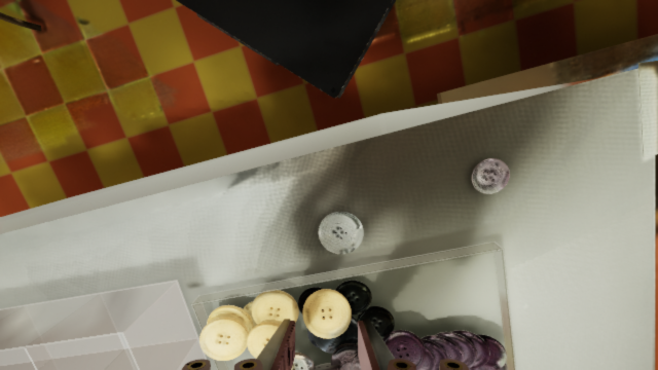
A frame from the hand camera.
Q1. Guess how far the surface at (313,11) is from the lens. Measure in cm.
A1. Roughly 75.7 centimeters

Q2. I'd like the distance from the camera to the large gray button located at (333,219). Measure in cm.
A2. Roughly 16.0 centimeters

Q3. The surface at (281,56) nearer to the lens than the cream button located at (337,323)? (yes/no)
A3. No

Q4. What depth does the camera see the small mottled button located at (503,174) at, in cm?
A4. Roughly 14.8 centimeters

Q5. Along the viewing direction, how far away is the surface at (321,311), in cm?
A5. Roughly 16.5 centimeters

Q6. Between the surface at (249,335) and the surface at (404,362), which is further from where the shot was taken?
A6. The surface at (249,335)

